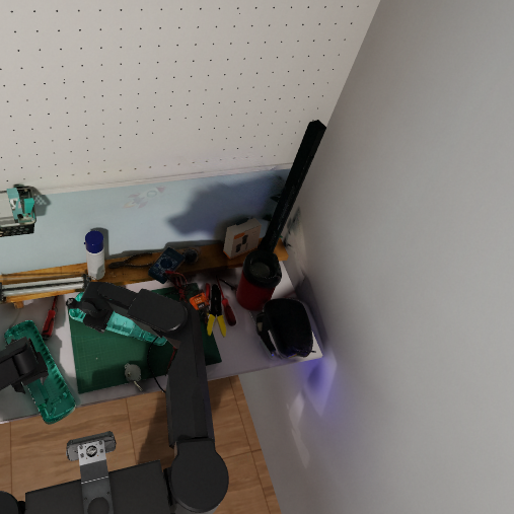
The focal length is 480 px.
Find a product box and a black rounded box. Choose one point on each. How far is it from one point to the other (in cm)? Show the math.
Product box: pixel (246, 240), depth ≈ 170.7 cm
Black rounded box: pixel (294, 314), depth ≈ 161.5 cm
Difference in the image plane ≈ 28.3 cm
Depth difference = 170.7 − 161.5 = 9.2 cm
Distance = √(difference in the image plane² + depth difference²) = √(28.3² + 9.2²) = 29.8 cm
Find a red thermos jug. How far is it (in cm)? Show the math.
Pixel: (267, 278)
Edges: (241, 277), (277, 285)
Size in the image = √((277 − 241)² + (285 − 277)²) = 37 px
Actual size ≈ 12.0 cm
Depth = focal length × actual size / size in the image = 480 × 12.0 / 37 = 155.7 cm
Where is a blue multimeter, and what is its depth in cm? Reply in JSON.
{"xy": [161, 270], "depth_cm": 164.7}
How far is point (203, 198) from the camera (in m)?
1.554
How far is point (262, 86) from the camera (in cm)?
124.7
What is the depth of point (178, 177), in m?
1.428
